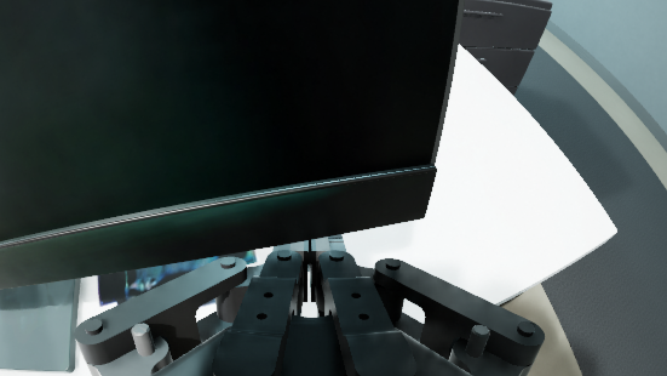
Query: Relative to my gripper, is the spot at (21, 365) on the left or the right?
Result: left
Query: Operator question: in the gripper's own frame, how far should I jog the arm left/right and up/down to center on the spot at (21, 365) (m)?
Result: left by 0.250 metres and down by 0.129 metres
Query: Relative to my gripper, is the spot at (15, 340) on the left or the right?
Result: left
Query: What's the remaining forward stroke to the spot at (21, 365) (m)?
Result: 0.012 metres
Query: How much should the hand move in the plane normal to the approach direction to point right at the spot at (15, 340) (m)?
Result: left by 0.265 metres and down by 0.116 metres
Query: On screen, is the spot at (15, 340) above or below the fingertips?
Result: below
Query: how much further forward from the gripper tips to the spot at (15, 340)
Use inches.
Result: 1.1 inches
